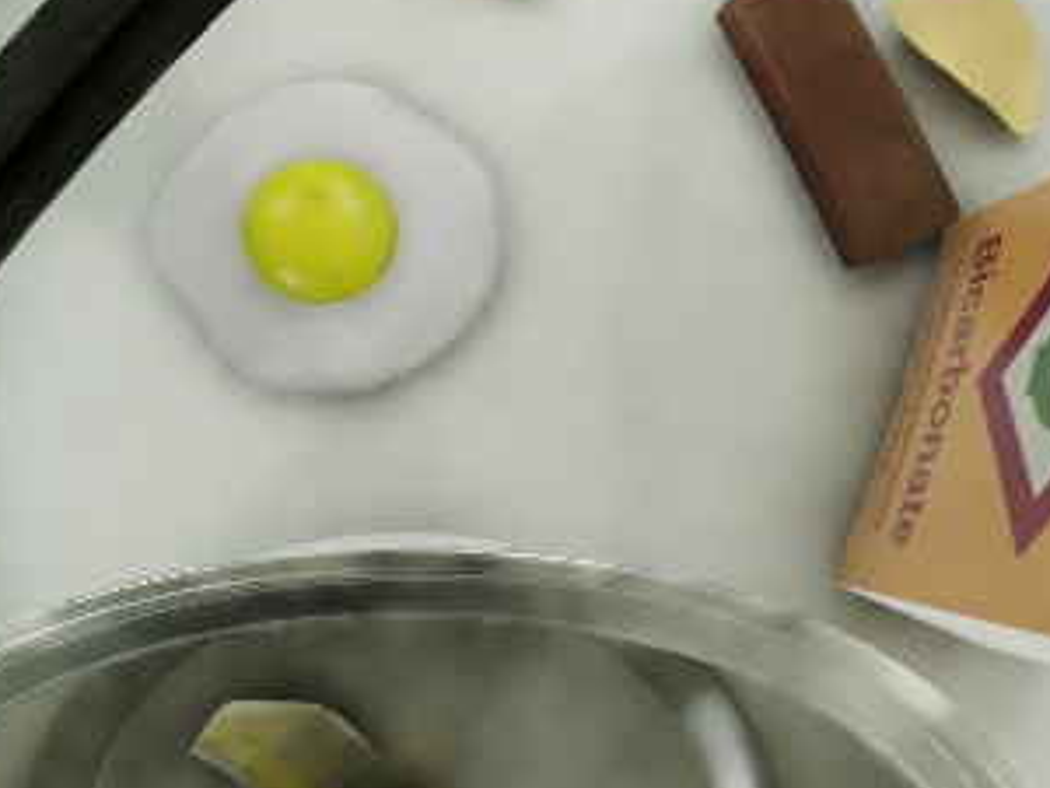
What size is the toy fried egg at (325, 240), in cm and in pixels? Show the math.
True size: about 6.6 cm
Edges: (213, 353), (440, 126)
Apparent size = sqrt((440 - 213)^2 + (353 - 126)^2) = 321 px
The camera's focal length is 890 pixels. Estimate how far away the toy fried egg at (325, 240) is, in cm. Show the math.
Distance = focal length * true size / apparent size = 890 * 6.6 / 321 = 18.3 cm
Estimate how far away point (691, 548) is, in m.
0.173
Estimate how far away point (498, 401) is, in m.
0.178
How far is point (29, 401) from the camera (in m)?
0.177
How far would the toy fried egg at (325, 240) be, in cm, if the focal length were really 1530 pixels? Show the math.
Distance = focal length * true size / apparent size = 1530 * 6.6 / 321 = 31.5 cm
